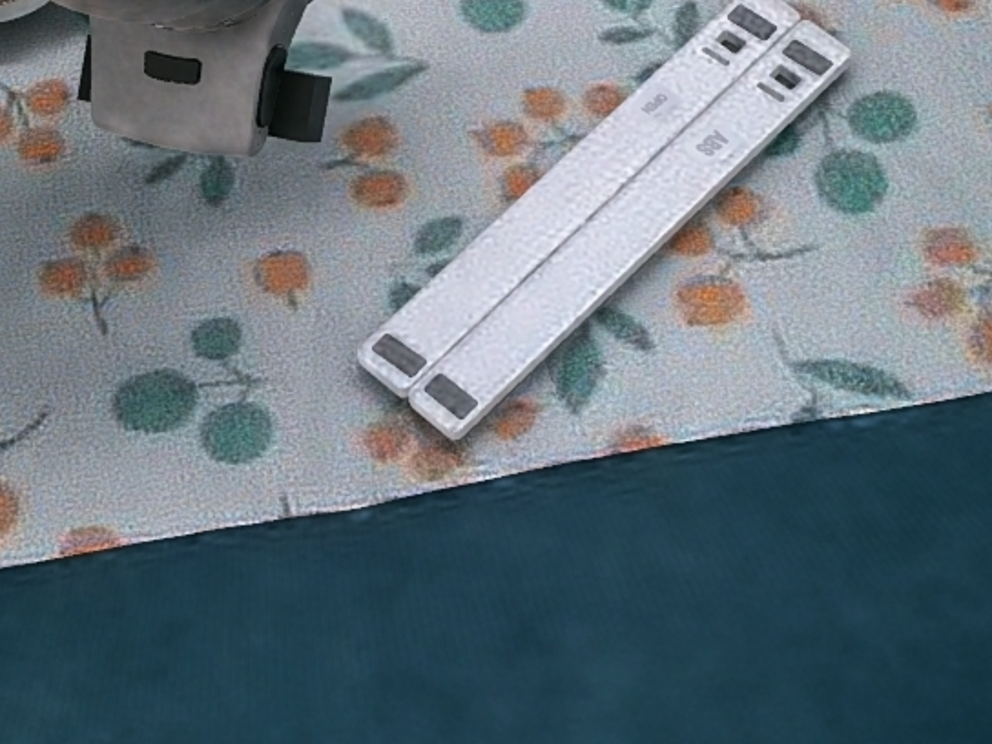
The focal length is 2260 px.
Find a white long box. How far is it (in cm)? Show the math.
Position in the image: (599, 241)
Opposite edges: (560, 160), (653, 256)
Size in the image = √((653 - 560)² + (256 - 160)²) = 134 px
Real size ≈ 6.2 cm
Depth = focal length · real size / size in the image = 2260 · 6.2 / 134 = 104.6 cm
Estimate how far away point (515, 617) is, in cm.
90.5
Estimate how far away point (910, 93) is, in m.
1.028
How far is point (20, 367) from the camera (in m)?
0.982
